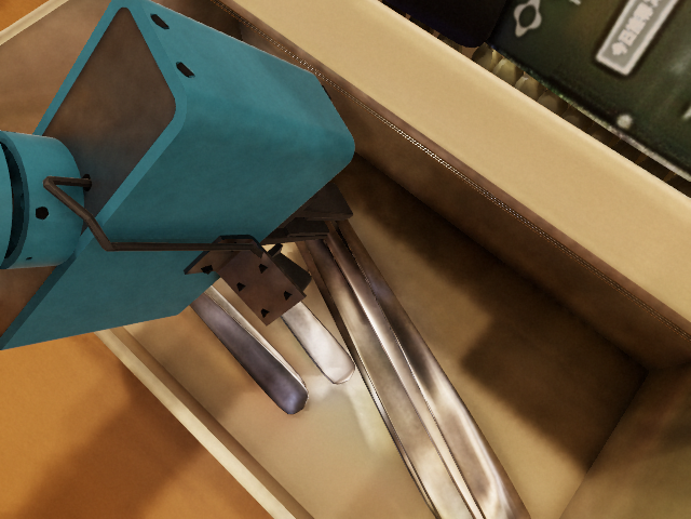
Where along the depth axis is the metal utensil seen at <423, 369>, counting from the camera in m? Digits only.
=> 0.278
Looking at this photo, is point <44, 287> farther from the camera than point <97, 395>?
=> No.
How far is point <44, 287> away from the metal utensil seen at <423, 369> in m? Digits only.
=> 0.196
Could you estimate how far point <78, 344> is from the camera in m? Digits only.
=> 0.306
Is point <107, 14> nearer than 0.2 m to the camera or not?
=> Yes.
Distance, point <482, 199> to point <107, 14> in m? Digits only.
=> 0.216
